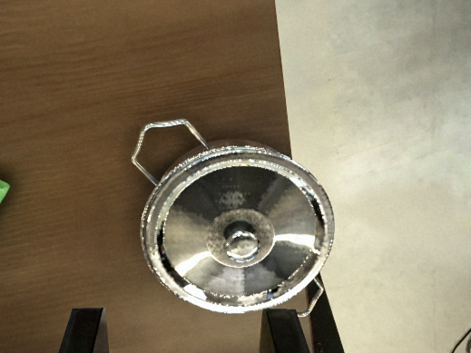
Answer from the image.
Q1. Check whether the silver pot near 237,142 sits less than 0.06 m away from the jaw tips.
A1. No.

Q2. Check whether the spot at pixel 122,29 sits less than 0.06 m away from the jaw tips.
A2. No.

